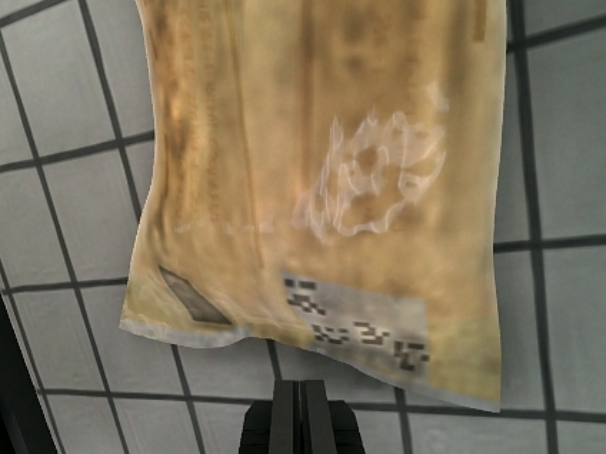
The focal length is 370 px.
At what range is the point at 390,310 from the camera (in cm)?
8.2

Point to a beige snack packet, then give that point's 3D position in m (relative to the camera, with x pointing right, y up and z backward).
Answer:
(295, 134), at (-0.002, 0.017, -0.071)

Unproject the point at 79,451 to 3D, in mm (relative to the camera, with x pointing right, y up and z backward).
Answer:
(-100, -101, -163)

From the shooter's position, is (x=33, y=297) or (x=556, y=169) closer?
(x=556, y=169)

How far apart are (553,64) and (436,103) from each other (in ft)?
0.128

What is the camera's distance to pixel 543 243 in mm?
94

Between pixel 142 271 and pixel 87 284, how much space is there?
0.053m

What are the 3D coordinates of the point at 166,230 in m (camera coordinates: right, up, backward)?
(-0.032, -0.001, -0.087)

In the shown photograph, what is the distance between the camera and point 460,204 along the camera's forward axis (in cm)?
7.4

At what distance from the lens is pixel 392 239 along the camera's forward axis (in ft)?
0.242

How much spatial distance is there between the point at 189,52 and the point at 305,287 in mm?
54

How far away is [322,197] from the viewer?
73 mm

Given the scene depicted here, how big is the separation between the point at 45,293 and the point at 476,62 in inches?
6.55

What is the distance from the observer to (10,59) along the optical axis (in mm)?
126

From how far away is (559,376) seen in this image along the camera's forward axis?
0.329ft

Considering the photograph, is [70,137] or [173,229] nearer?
[173,229]

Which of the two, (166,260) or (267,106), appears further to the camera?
(166,260)

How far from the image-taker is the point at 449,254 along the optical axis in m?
0.076
